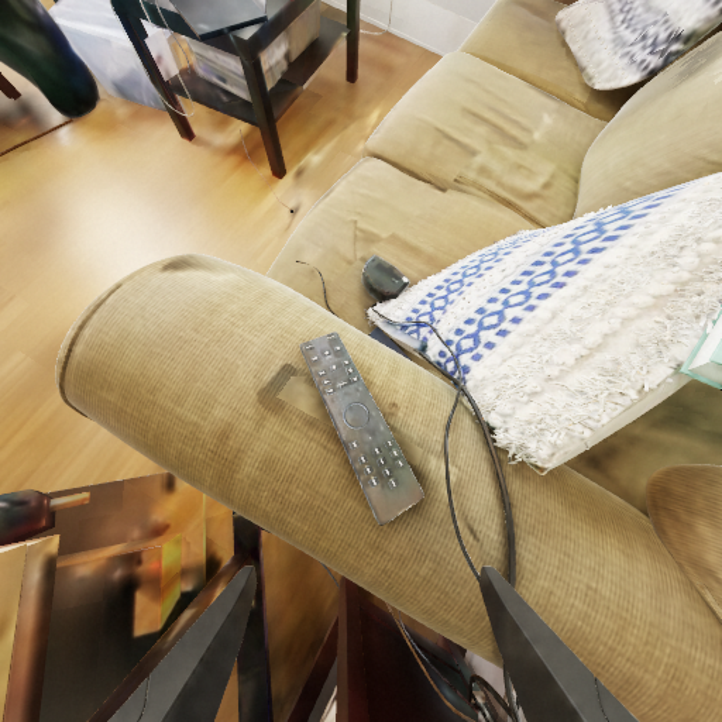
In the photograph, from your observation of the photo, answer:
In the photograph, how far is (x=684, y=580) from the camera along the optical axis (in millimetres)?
224

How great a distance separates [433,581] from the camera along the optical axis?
0.223 metres

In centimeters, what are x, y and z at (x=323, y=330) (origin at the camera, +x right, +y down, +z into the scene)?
(-4.3, -3.5, 29.5)

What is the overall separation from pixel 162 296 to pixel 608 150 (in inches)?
37.73

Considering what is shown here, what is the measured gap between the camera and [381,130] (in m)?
0.651

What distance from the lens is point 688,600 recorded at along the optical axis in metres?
0.216

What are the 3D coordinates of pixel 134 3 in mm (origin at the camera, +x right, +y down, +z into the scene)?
(-761, -1202, 859)

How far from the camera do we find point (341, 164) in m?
1.295

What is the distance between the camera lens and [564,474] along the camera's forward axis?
10.60 inches

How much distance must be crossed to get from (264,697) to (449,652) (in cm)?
49.4

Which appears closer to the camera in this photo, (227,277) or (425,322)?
(227,277)

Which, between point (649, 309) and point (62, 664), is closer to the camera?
point (649, 309)

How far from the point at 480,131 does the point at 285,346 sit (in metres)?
0.813

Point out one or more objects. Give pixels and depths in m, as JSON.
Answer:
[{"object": "black remote control", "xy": [336, 378], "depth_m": 0.238}, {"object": "small black block", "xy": [381, 281], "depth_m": 0.485}]

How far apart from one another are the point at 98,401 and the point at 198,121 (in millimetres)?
1765

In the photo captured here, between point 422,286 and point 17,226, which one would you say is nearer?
point 422,286

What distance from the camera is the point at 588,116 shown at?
0.764m

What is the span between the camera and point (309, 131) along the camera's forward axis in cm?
134.6
